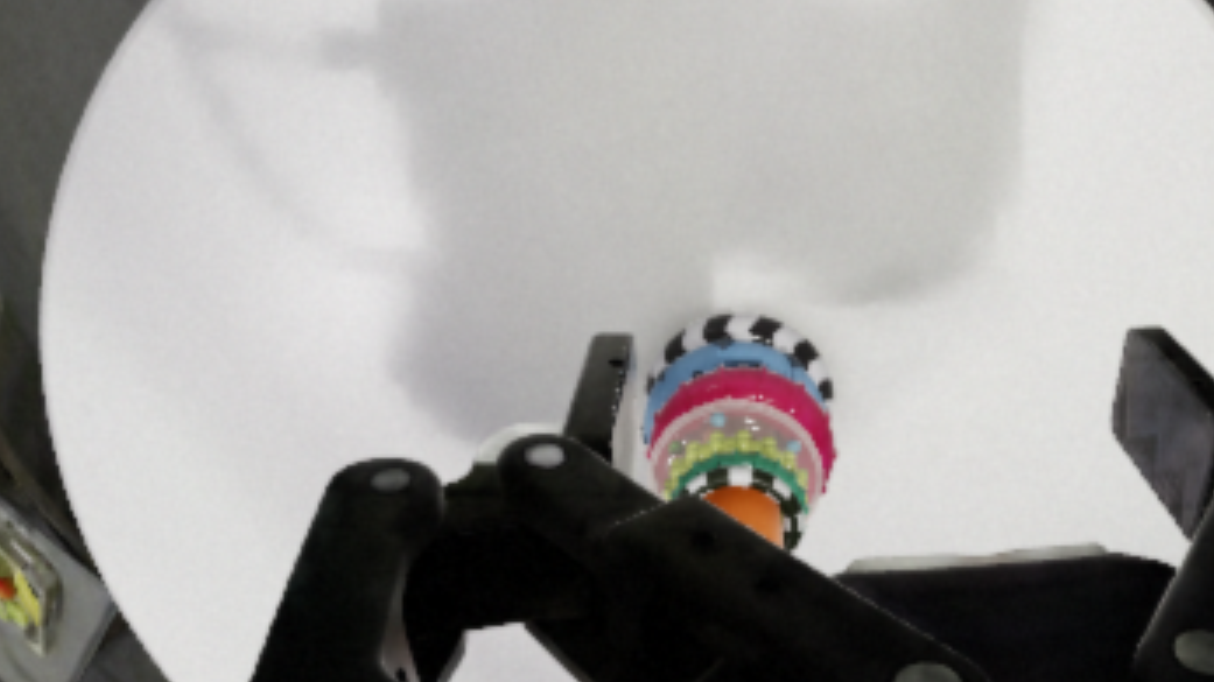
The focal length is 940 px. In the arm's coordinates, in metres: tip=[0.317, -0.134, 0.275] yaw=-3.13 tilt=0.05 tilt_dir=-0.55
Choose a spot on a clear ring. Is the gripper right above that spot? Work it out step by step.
Clear ring: pixel (792, 435)
Spot straight below the gripper: (789, 93)
Offset right in the picture ~ -0.001 m
Offset up in the picture ~ -0.141 m
Picture right, in the arm's axes = (cos(yaw), sin(yaw)) = (cos(-3.13), sin(-3.13)) = (-1.000, -0.012)
Picture up, in the arm's axes = (-sin(yaw), cos(yaw)) = (0.012, -1.000)
Move = offset right * picture right + offset up * picture up = -0.001 * (-1.000, -0.012) + (-0.141) * (0.012, -1.000) = (-0.001, 0.141) m
Target = tip + move = (0.317, -0.134) + (-0.001, 0.141) = (0.316, 0.007) m
Length of the move = sqrt((-0.001)**2 + 0.141**2) = 0.141 m
Lined up (within 0.02 m)? 0.141 >= 0.02, so no
